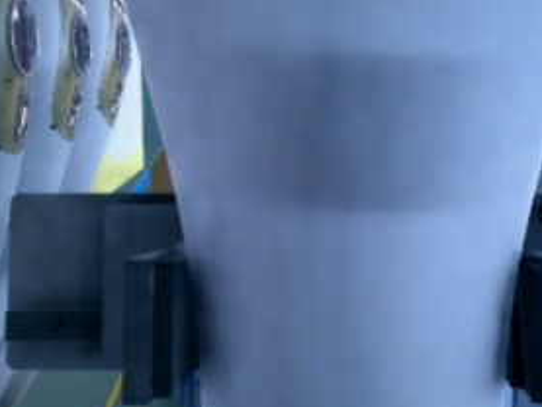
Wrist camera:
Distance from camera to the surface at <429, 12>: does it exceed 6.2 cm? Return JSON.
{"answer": true}
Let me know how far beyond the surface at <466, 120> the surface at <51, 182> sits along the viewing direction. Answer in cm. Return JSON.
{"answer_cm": 25.6}
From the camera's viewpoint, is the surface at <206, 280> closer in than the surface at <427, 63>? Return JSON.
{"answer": false}
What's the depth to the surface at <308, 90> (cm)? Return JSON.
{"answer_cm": 10.7}
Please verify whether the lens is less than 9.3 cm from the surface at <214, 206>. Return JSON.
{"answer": false}
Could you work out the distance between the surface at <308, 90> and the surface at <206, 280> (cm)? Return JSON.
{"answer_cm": 3.5}
